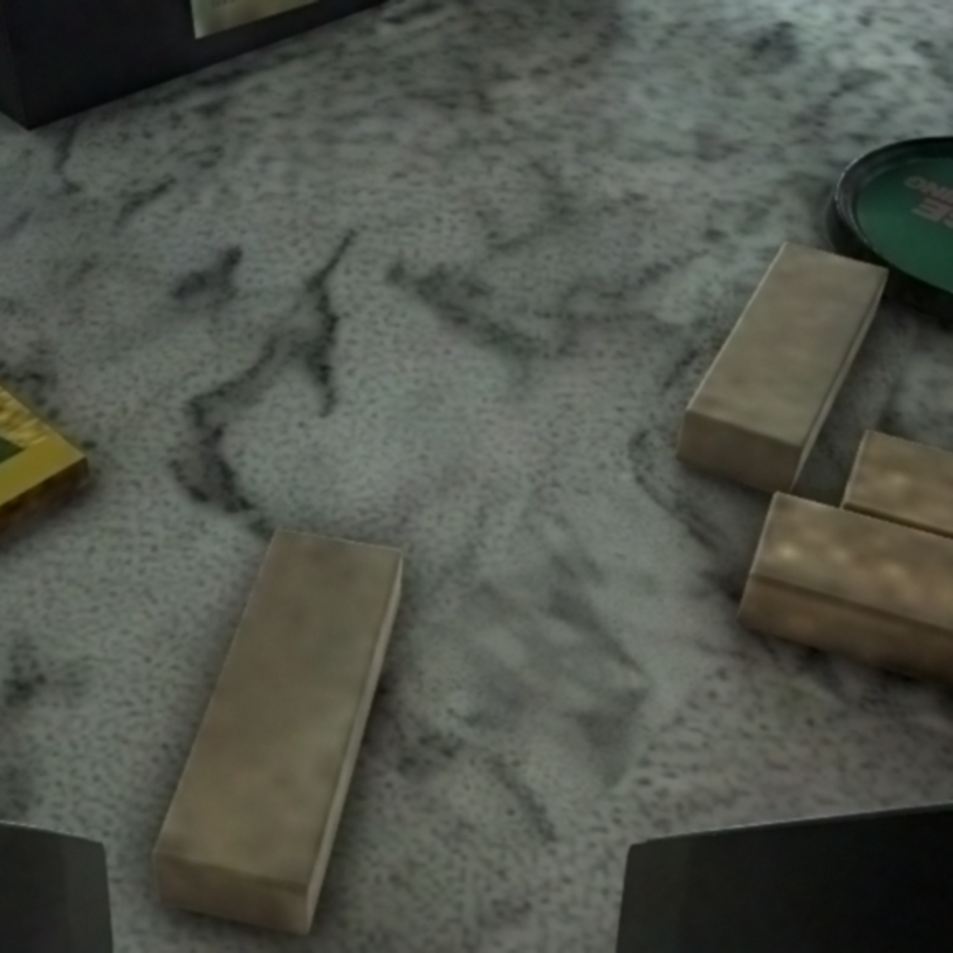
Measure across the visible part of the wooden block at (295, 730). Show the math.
Physical size: about 2.7 cm
Endpoints: (208, 706), (358, 748)
Apparent size = sqrt((358 - 208)^2 + (748 - 706)^2) = 156 px
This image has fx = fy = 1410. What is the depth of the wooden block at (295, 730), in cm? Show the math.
Depth = focal length * physical size / apparent size = 1410 * 2.7 / 156 = 24.4 cm
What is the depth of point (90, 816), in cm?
24.4
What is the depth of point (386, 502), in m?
0.301
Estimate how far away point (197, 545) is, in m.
0.292
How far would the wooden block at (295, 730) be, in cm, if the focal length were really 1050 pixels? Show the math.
Depth = focal length * physical size / apparent size = 1050 * 2.7 / 156 = 18.2 cm
